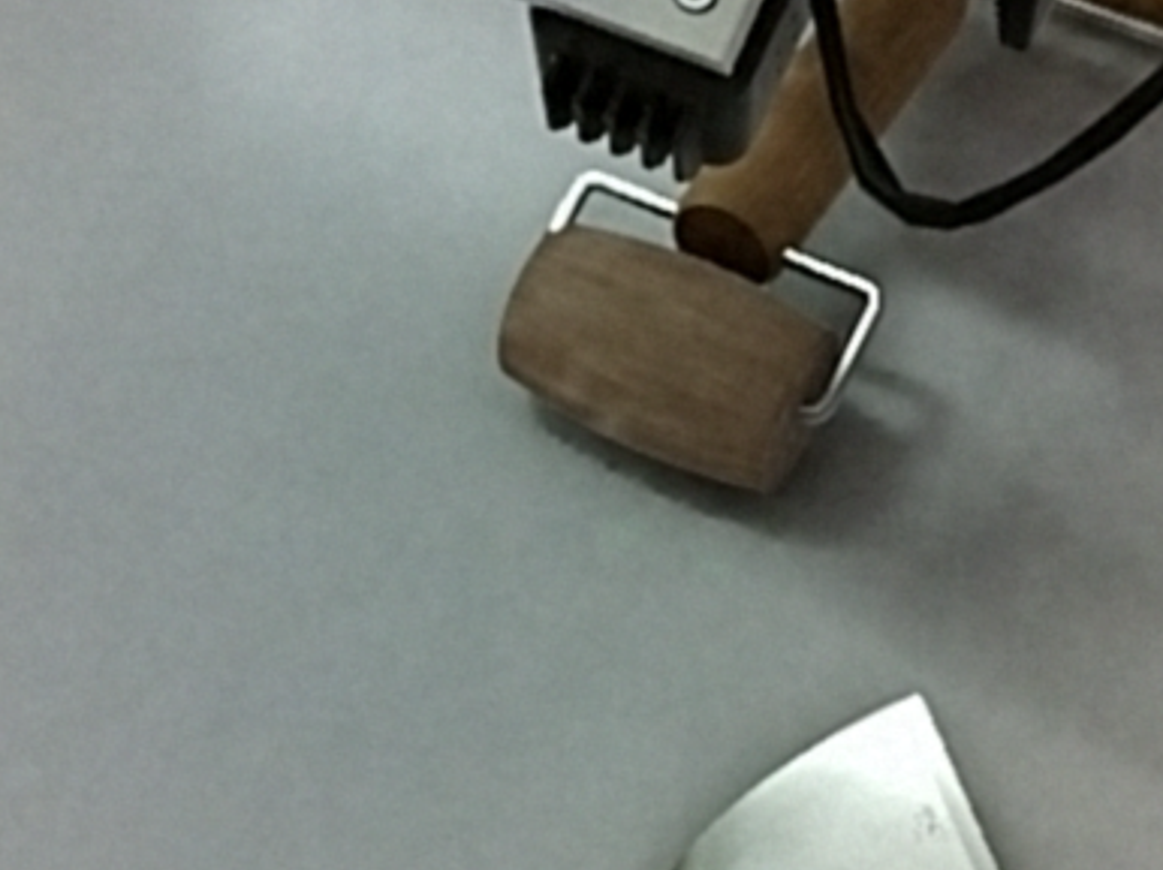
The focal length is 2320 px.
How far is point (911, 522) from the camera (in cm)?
43.5
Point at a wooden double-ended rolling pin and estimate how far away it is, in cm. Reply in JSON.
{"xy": [607, 299], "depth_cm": 42.1}
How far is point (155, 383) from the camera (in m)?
0.46
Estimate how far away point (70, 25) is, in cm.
51.5
